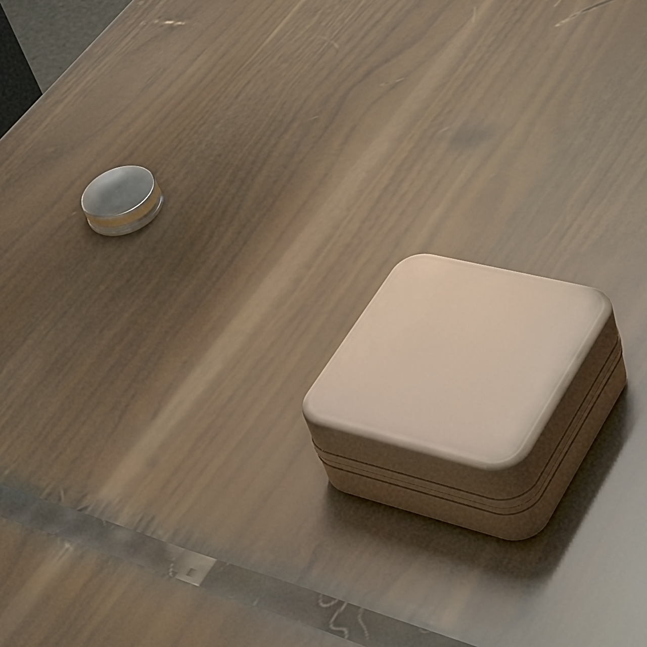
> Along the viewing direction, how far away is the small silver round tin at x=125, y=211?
about 883mm
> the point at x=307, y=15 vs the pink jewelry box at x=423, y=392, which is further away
the point at x=307, y=15
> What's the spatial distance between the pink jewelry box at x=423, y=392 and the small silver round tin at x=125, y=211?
about 244mm
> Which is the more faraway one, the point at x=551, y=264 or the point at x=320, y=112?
the point at x=320, y=112
